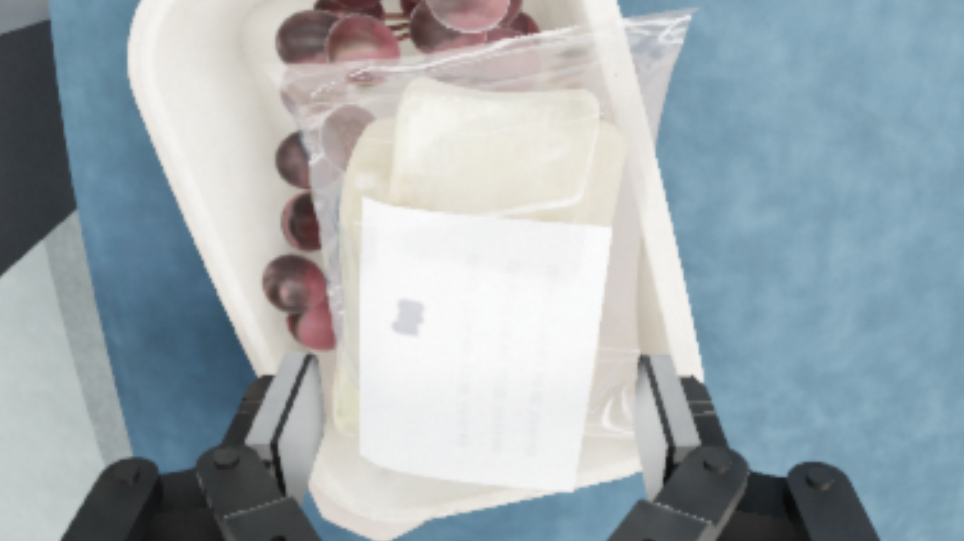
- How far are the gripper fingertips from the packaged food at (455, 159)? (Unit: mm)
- 52 mm
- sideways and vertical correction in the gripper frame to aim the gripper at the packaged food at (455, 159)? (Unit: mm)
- 4 mm to the left; 52 mm up
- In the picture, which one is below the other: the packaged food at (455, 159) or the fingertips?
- the fingertips
